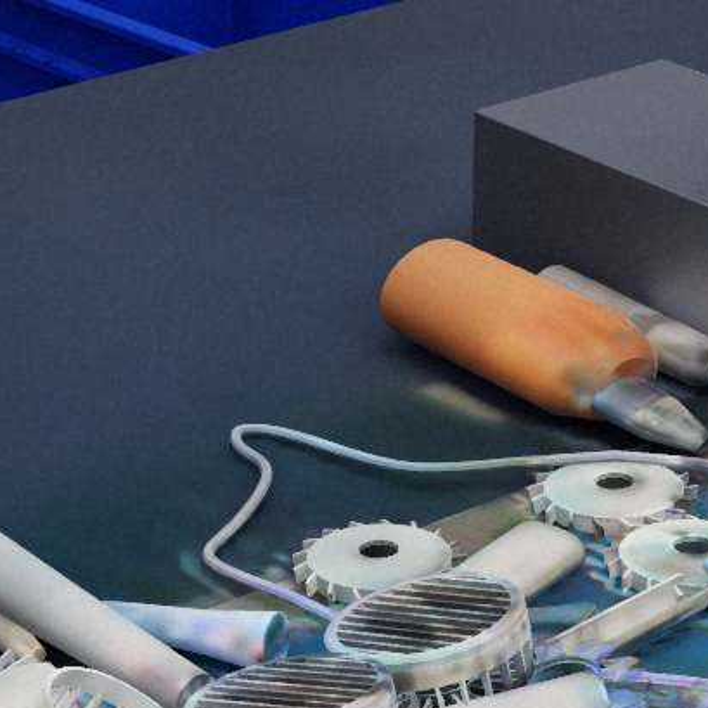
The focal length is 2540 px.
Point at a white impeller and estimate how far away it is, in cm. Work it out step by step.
Location: (625, 495)
Edge pixels: (531, 501), (697, 501)
Size in pixels = 697 - 531 = 166 px
Actual size ≈ 5.7 cm
Depth = focal length × actual size / size in pixels = 2540 × 5.7 / 166 = 87.2 cm
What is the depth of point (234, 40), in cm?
241.6
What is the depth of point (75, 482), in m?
0.933
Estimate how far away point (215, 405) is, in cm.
98.3
